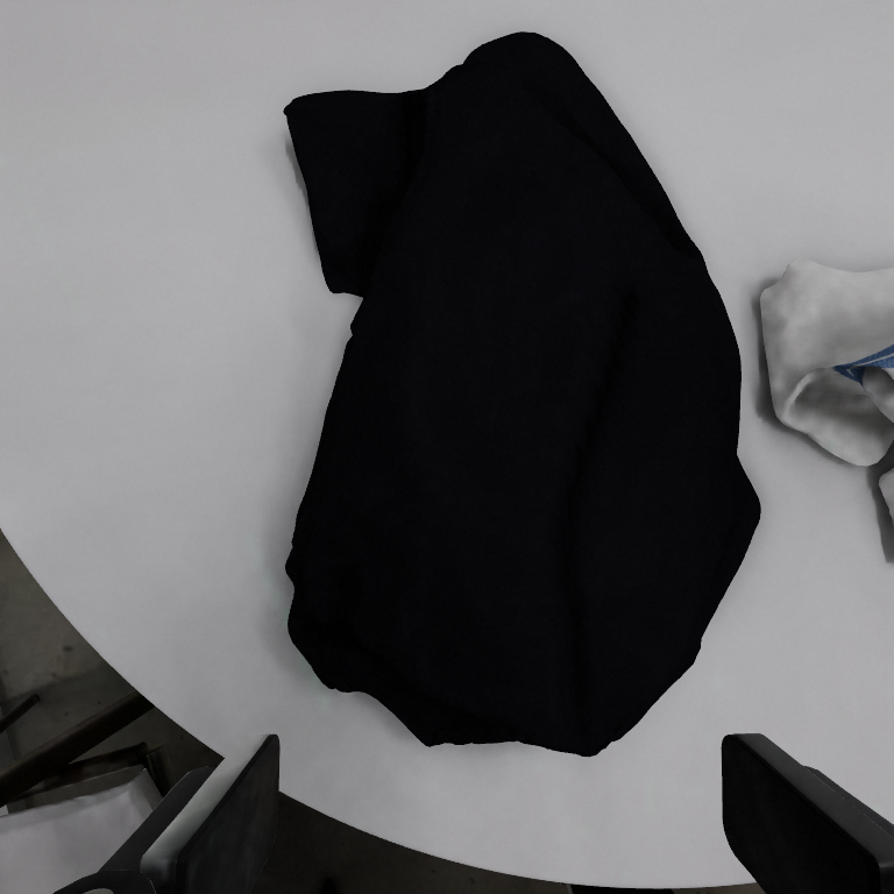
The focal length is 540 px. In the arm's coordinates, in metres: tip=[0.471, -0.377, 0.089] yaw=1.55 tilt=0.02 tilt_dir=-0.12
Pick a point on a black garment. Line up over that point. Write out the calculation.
Black garment: pixel (545, 433)
Going straight down, the gripper lands at: (471, 604)
Error right in the image ≈ 0.034 m
Error up in the image ≈ 0.076 m
Image right, in the arm's axes = (cos(yaw), sin(yaw)) = (cos(1.55), sin(1.55)) = (0.021, 1.000)
Image up, in the arm's axes = (-sin(yaw), cos(yaw)) = (-1.000, 0.021)
Move = error right × image right + error up × image up = 0.034 × (0.021, 1.000) + 0.076 × (-1.000, 0.021) = (-0.075, 0.036) m
New position = tip + move = (0.471, -0.377) + (-0.075, 0.036) = (0.396, -0.341) m
Distance to move = √((-0.075)² + 0.036²) = 0.083 m
Lined up before the move (within 0.02 m)? 0.083 ≥ 0.02, so no
